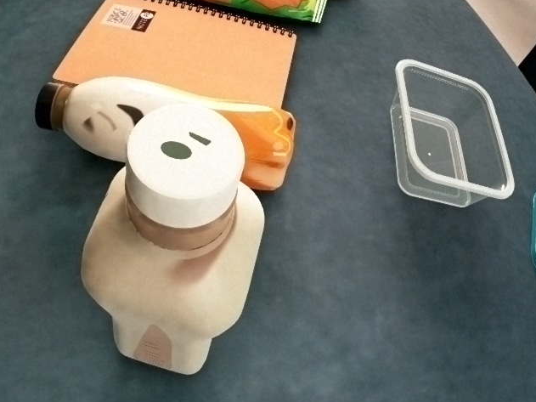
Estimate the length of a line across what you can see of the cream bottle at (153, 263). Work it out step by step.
Actual size ≈ 5.8 cm
Opposite edges: (84, 246), (248, 287)
Apparent size = sqrt((248 - 84)^2 + (287 - 246)^2) = 169 px
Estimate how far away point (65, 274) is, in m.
0.299
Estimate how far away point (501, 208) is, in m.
0.405
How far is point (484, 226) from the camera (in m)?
0.390
